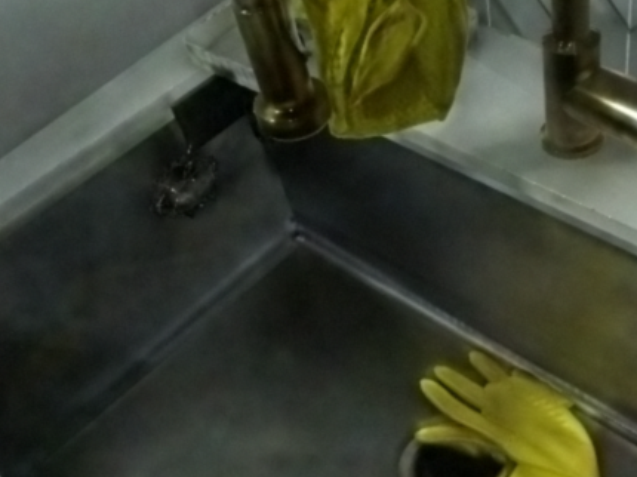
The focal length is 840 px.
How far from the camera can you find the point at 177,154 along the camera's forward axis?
0.842 metres

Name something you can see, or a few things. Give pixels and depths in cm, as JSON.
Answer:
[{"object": "faucet spout", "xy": [283, 61], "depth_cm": 53.7}, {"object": "steel wool", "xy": [174, 193], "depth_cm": 81.0}]

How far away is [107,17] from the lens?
0.837 metres

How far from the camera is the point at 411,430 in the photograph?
781 mm

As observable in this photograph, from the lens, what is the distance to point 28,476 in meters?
0.852

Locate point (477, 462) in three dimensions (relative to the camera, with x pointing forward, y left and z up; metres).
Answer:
(0.737, -0.145, -0.204)

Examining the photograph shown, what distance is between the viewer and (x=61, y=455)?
86.1cm

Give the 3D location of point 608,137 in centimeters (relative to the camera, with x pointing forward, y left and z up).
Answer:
(64.7, -22.7, 8.0)

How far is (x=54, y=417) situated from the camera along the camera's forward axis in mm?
864

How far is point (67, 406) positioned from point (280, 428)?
22.0 centimetres

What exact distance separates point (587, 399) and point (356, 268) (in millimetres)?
306

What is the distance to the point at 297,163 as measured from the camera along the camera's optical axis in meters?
0.895

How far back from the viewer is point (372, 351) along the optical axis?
2.819ft
